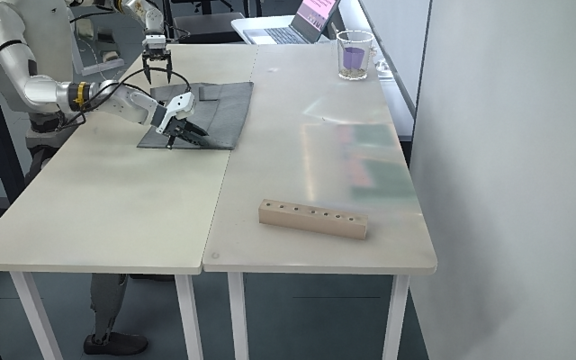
shallower of the clear container near (360, 51) and the point at (398, 261):
The point at (398, 261).
the wooden block near (319, 223) z-depth:
0.89 m.
camera proximity the point at (163, 262) vs the point at (197, 281):
The point at (163, 262).
